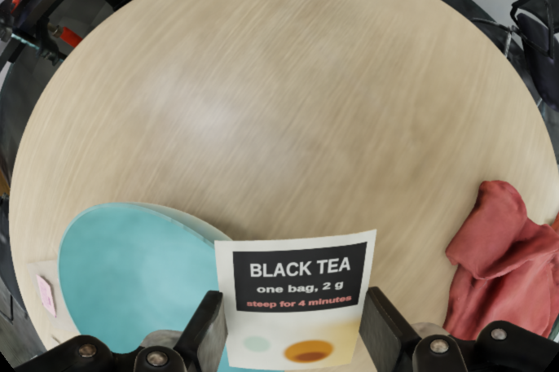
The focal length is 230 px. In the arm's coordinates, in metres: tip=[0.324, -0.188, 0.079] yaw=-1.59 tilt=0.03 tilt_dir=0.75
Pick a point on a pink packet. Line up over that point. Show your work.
Pink packet: at (46, 286)
Where the gripper would land: (288, 244)
Error right in the image ~ -0.310 m
Error up in the image ~ -0.102 m
Image right, in the arm's axes = (cos(yaw), sin(yaw)) = (cos(-1.59), sin(-1.59)) = (-0.019, -1.000)
Image up, in the arm's axes = (-sin(yaw), cos(yaw)) = (1.000, -0.019)
Move = error right * image right + error up * image up = -0.310 * (-0.019, -1.000) + (-0.102) * (1.000, -0.019) = (-0.096, 0.312) m
Target = tip + move = (0.324, -0.188) + (-0.096, 0.312) = (0.228, 0.124) m
Distance to move = sqrt((-0.096)**2 + 0.312**2) = 0.326 m
Lined up before the move (within 0.02 m)? 0.326 >= 0.02, so no
